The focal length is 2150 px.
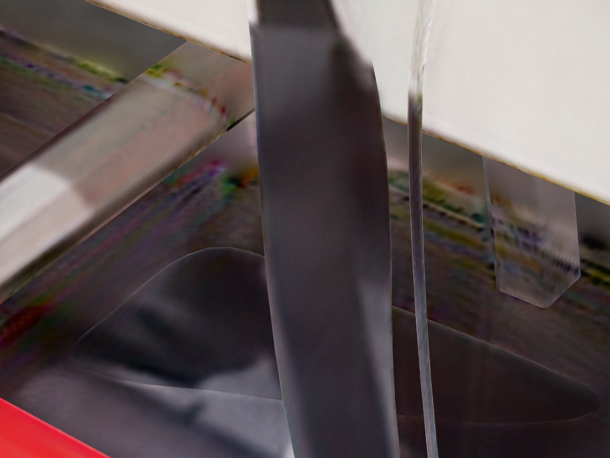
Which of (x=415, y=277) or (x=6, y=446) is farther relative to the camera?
(x=6, y=446)

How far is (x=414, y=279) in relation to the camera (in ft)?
2.205

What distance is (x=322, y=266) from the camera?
2.374 feet

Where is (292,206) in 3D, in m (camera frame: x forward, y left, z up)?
(0.713, 0.004, 0.008)

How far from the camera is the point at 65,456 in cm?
89.0

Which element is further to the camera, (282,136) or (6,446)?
(6,446)

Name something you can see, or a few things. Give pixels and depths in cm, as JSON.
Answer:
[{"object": "cord", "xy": [415, 84], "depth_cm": 62.3}]

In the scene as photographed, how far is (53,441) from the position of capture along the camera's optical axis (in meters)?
0.898

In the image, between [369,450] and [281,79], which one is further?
[369,450]

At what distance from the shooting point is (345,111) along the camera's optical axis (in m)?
0.682

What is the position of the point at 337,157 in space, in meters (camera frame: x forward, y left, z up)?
(0.695, -0.010, 0.023)

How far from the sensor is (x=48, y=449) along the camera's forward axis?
894 mm

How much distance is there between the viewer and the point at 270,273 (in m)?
0.729

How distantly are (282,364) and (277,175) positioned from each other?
0.247 ft

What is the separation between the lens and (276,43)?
0.680 m

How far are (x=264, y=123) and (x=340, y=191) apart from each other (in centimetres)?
3.3

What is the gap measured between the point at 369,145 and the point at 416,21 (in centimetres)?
8.7

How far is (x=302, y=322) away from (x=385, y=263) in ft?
0.128
